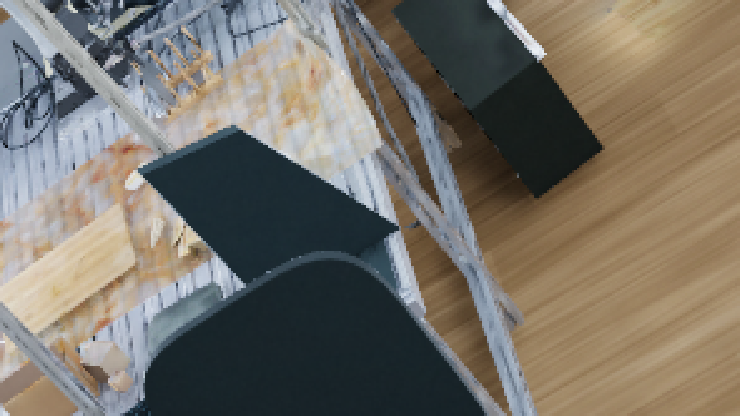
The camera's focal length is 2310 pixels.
Less than 3.1 metres between the lens and the wooden cutting board at pixel x=53, y=281? Answer yes or no. No.
Along the viewing direction, how far away is pixel x=319, y=33? Report lengths in m. Roughly is fine. Around 4.8 metres.
Is pixel x=171, y=412 less than 2 metres away from where the picture was taken? Answer yes or no. No.
What distance is pixel x=723, y=48 from the camera at? Report lengths in m. Roughly is fine. Around 5.3 metres.
What is the depth value of pixel x=595, y=184? Report lengths in m. Roughly is fine. Around 5.3 metres.
Let me check the distance from pixel x=558, y=159 to pixel x=595, y=184. Report lengths in m. Roughly is fine. Around 0.1 metres.
Now find how far pixel x=319, y=33 is from pixel x=171, y=412. Report lengths in m. Roughly is fine. Around 1.2 metres.
Check whether the distance from the camera to pixel x=691, y=264 is below 10 metres. Answer yes or no. Yes.
